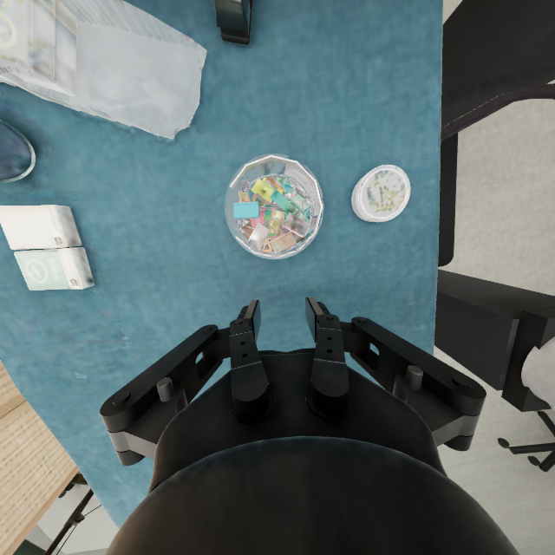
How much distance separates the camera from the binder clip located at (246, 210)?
The camera is 17.8 cm from the binder clip located at (246, 210).
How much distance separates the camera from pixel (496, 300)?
The camera is 33.3 cm from pixel (496, 300).
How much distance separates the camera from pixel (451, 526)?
The camera is 2.1 cm from pixel (451, 526).
